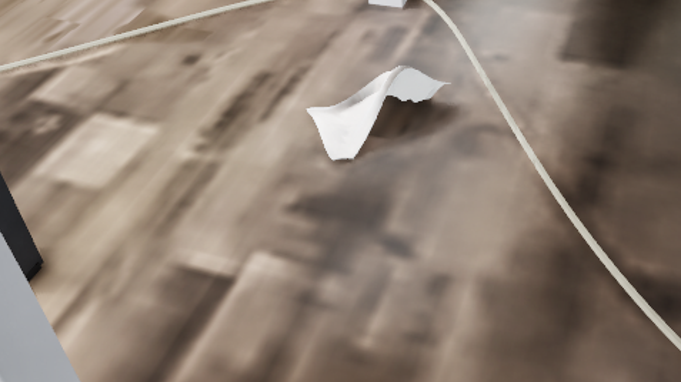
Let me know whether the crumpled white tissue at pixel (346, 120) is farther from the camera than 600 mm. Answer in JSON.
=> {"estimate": true}
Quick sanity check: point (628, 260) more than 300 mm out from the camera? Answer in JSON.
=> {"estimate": true}
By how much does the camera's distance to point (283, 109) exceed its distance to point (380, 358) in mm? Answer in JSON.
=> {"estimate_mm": 273}
